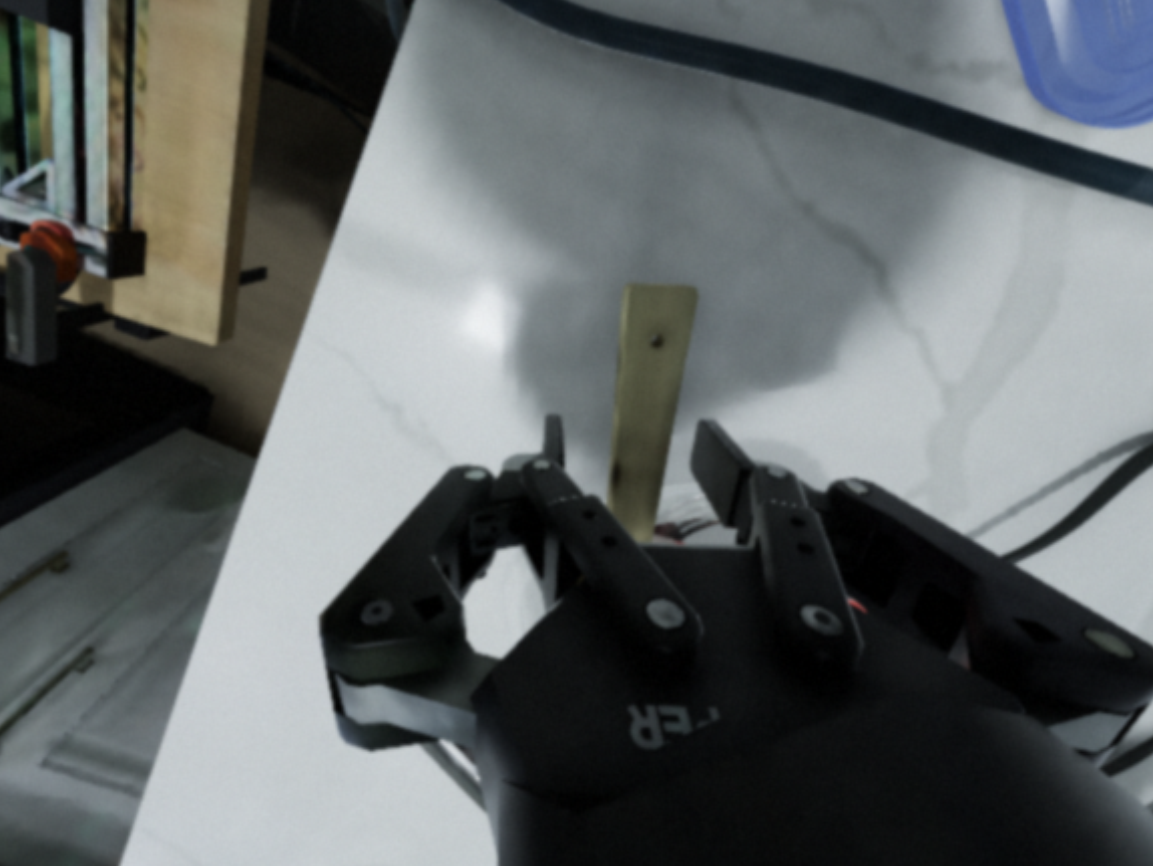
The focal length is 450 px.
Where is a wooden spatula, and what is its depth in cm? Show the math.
Pixel: (659, 366)
Opposite edges: (615, 404), (674, 415)
Apparent size = √((674 − 615)² + (415 − 404)²) = 60 px
Actual size ≈ 2.3 cm
Distance = focal length × actual size / apparent size = 450 × 2.3 / 60 = 17.2 cm
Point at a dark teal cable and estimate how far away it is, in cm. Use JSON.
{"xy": [858, 99], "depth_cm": 13.6}
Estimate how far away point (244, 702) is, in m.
0.310
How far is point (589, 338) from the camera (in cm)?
20.9
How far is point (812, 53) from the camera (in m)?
0.167
